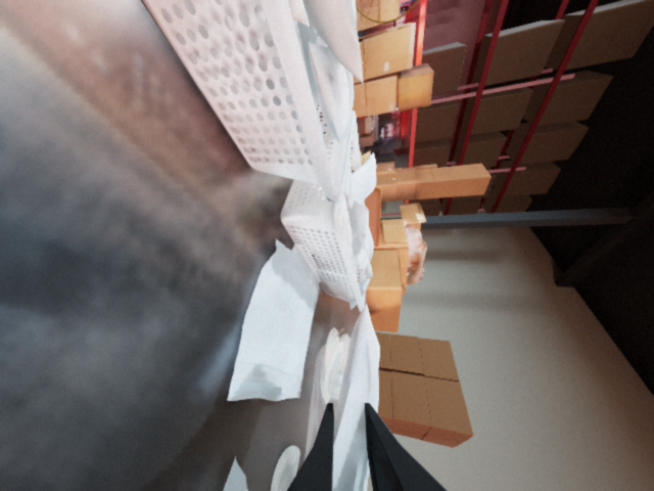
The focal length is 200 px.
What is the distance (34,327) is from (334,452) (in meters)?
0.152

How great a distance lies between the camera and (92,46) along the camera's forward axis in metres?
0.117

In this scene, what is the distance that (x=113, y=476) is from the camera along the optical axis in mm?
124

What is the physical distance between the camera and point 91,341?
11.5 centimetres

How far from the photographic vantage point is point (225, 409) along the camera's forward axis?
0.694ft

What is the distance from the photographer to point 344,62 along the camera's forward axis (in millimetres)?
198

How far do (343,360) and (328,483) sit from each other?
0.625 m

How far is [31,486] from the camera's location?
3.74 inches

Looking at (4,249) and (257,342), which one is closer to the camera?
(4,249)

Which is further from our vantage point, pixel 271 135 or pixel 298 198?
pixel 298 198

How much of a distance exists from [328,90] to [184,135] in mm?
144

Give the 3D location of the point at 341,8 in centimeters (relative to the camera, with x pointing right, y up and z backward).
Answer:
(1.2, 19.7, -16.5)

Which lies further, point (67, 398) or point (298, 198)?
point (298, 198)

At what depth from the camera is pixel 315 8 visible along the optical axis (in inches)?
6.73

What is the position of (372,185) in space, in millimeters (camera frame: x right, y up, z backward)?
(121, 159, -528)

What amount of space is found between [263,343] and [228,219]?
16.0 cm

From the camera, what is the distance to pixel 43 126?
0.100 meters
